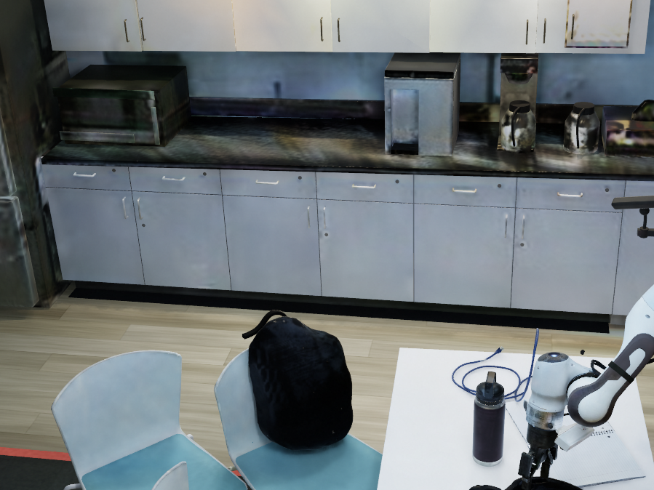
camera depth of the black backpack seen at x=286, y=384 (m)	3.25
the dark water bottle seen at x=486, y=427 distance from the spot at pixel x=299, y=367 (m)	0.73
sensor-to-dark water bottle seen at x=486, y=427 distance (m)	2.75
